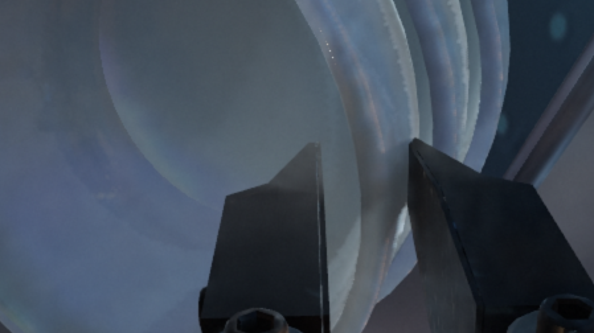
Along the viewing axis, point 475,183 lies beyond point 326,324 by 2.5 cm.
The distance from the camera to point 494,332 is 7.4 cm.
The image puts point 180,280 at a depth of 18.1 cm.
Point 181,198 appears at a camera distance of 18.9 cm.
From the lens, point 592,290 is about 7.5 cm away.
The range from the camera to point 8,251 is 17.6 cm.
